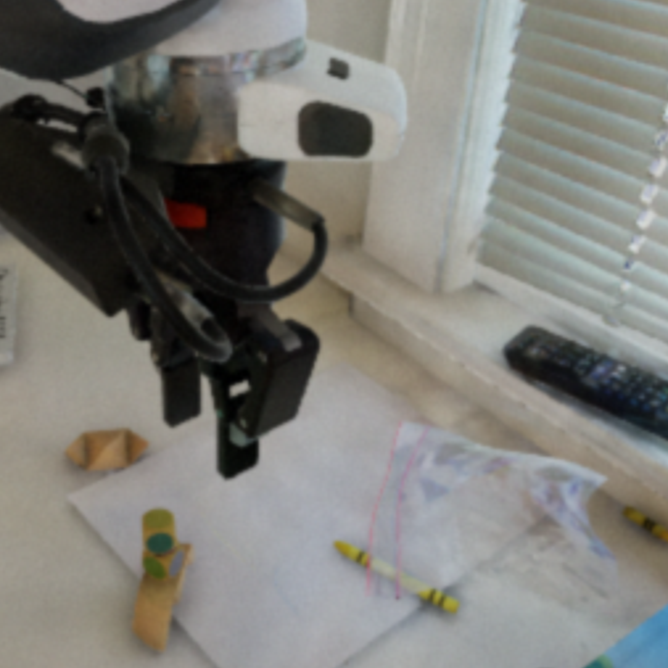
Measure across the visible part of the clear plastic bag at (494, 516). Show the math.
Actual size: about 13.6 cm
Edges: (375, 508), (588, 523)
Size in the image = sqrt((588 - 375)^2 + (523 - 508)^2) = 214 px
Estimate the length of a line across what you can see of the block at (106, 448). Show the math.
Actual size: about 6.2 cm
Edges: (63, 453), (147, 445)
Size in the image = sqrt((147 - 63)^2 + (453 - 445)^2) = 84 px
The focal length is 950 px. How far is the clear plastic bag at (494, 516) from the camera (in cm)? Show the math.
Depth = focal length * actual size / size in the image = 950 * 13.6 / 214 = 60.4 cm
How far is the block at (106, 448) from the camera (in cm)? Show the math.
Depth = focal length * actual size / size in the image = 950 * 6.2 / 84 = 70.1 cm
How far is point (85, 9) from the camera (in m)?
0.297
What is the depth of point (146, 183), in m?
0.371
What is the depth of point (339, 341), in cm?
86.9
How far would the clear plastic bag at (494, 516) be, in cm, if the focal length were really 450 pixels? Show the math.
Depth = focal length * actual size / size in the image = 450 * 13.6 / 214 = 28.6 cm
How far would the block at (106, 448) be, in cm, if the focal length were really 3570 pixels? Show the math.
Depth = focal length * actual size / size in the image = 3570 * 6.2 / 84 = 263.5 cm
